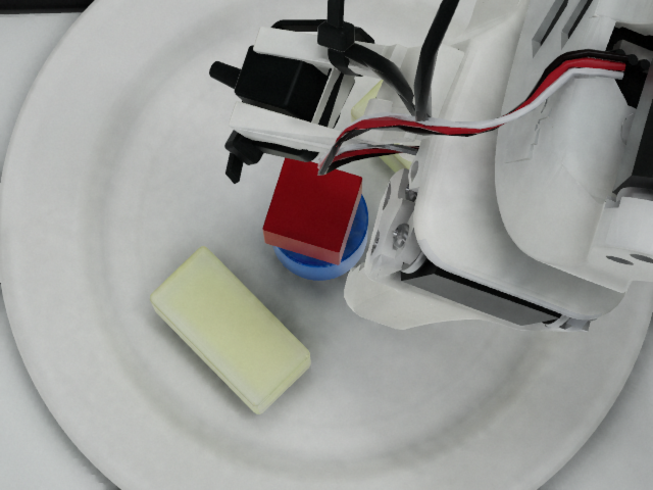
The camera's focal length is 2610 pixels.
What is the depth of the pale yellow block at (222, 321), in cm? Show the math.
True span ≈ 4.2 cm
Edge pixels: (173, 271), (287, 387)
Apparent span = √((287 - 173)² + (387 - 271)²) = 163 px
Distance = focal length · true span / apparent span = 2610 · 4.2 / 163 = 67.3 cm
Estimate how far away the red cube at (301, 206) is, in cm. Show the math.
True span ≈ 2.2 cm
Edge pixels: (272, 197), (352, 222)
Apparent span = √((352 - 272)² + (222 - 197)²) = 84 px
Distance = focal length · true span / apparent span = 2610 · 2.2 / 84 = 68.4 cm
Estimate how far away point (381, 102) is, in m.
0.53
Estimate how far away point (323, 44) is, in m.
0.54
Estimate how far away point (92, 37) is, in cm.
68.7
